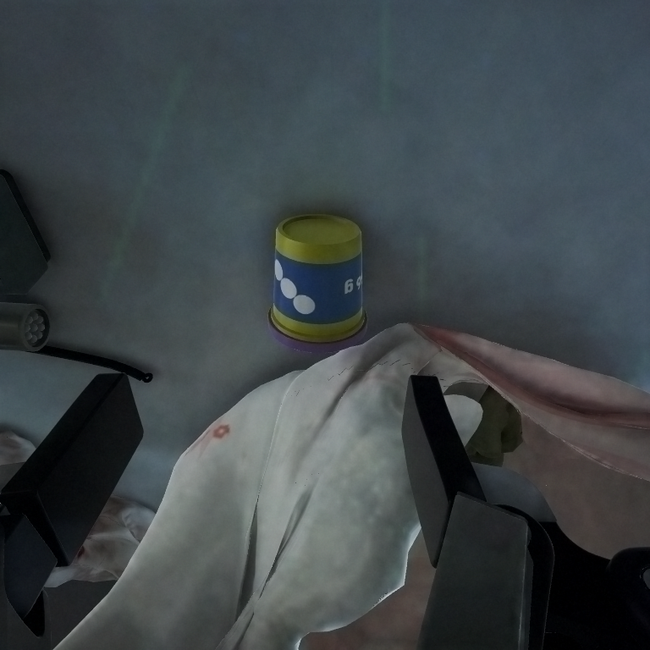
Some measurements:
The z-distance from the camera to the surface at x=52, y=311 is 23.5 centimetres.
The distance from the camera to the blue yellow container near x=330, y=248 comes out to 16.2 centimetres.
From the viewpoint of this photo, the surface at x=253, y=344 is 25.8 centimetres away.
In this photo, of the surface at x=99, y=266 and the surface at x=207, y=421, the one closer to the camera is the surface at x=99, y=266.
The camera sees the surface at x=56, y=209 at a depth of 18.9 centimetres.
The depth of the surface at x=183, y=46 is 14.4 centimetres.
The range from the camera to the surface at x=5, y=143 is 16.7 centimetres.
